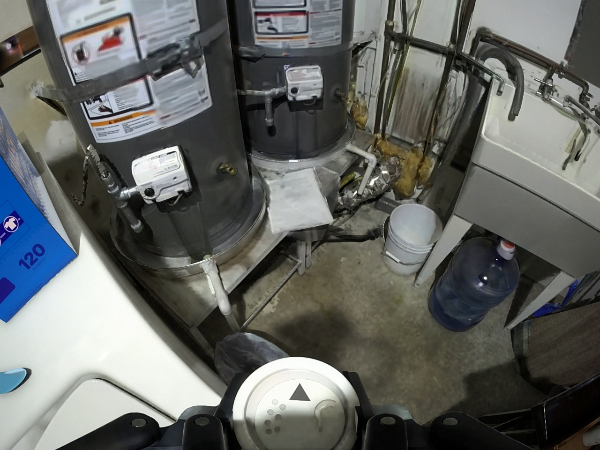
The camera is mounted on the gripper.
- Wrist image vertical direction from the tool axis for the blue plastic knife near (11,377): down
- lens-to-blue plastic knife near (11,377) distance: 22.0 cm
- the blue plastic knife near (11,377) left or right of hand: left
